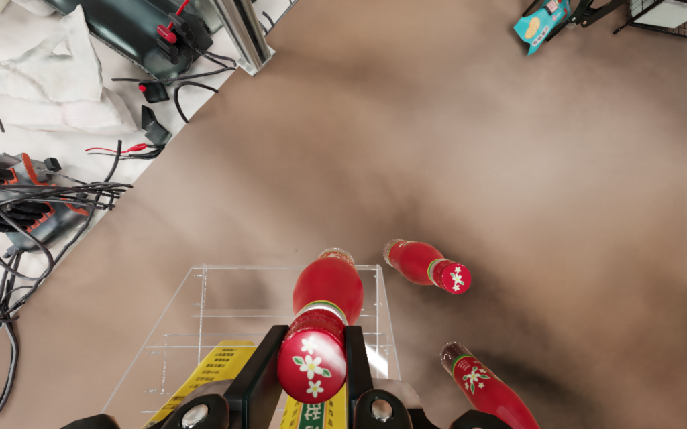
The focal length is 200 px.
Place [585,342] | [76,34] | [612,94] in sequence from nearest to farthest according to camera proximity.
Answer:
[76,34] → [585,342] → [612,94]

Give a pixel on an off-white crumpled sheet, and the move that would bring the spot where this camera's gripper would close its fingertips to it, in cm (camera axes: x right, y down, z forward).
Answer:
(54, 81), offset (-44.2, -26.7, 22.8)

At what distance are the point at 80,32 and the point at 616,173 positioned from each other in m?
0.96

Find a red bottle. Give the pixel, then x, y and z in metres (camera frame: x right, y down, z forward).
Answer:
(478, 389), at (0.174, 0.226, 0.259)

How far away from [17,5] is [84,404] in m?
0.73

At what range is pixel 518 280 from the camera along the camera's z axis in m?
0.36

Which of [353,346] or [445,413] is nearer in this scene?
[353,346]

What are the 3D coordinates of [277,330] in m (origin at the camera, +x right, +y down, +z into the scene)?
(-0.027, 0.048, 0.082)

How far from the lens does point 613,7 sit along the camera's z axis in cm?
30.7

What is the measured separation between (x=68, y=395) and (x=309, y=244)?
18.20 inches

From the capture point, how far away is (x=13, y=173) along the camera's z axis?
0.32m

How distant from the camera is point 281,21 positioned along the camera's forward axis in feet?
1.25

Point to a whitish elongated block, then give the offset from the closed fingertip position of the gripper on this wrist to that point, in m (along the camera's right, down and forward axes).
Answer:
(37, 118), offset (-0.477, -0.212, 0.234)

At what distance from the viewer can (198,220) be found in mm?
354

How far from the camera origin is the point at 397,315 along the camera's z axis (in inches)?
13.93

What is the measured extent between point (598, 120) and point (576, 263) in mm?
281

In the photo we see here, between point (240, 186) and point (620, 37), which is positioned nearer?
point (240, 186)

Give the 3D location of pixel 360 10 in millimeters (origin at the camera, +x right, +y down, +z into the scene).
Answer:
(33, -395, 389)

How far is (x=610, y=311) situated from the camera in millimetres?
365

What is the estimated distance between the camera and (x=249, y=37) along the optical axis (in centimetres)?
31.4
